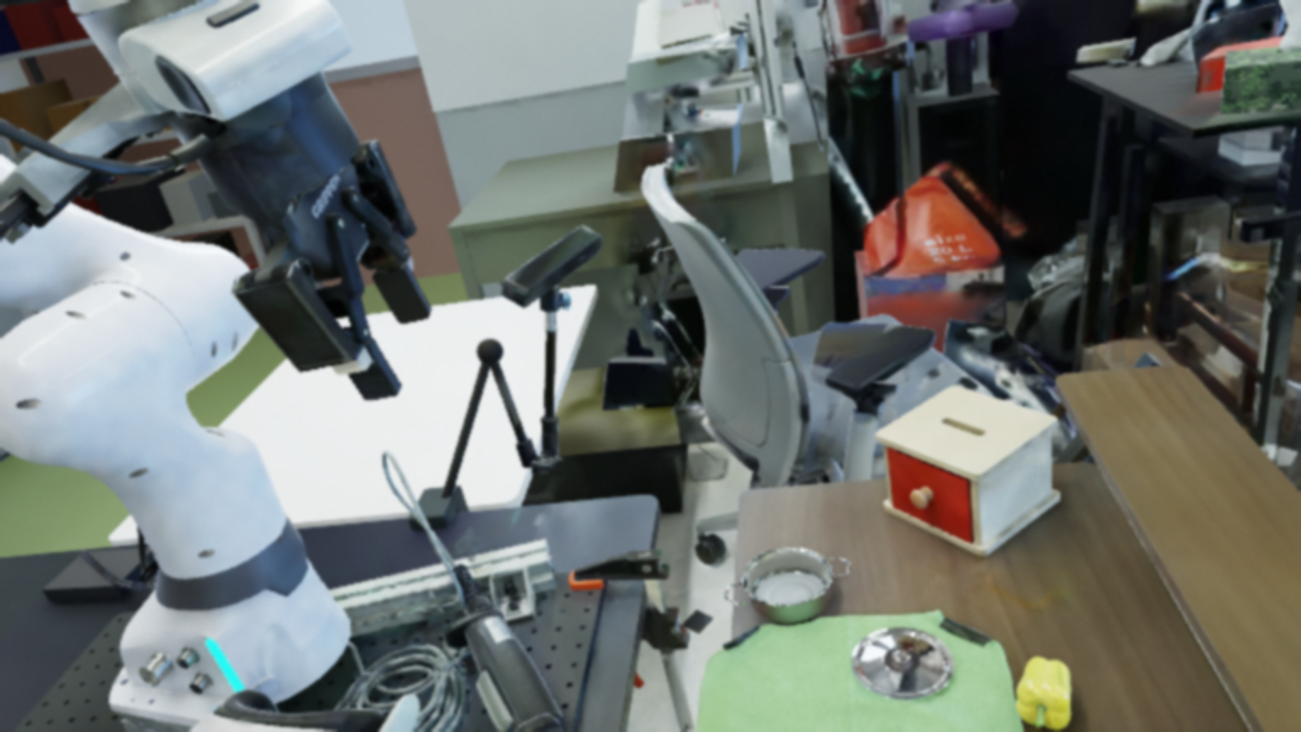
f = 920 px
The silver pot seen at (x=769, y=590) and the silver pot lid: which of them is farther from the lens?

silver pot

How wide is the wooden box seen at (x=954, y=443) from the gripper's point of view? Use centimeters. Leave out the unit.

22

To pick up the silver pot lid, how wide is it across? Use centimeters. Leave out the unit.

10

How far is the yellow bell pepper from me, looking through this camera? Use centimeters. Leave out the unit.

81

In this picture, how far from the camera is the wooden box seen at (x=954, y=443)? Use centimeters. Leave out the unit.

105

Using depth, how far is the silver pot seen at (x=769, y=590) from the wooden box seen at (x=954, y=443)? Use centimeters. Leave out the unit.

27

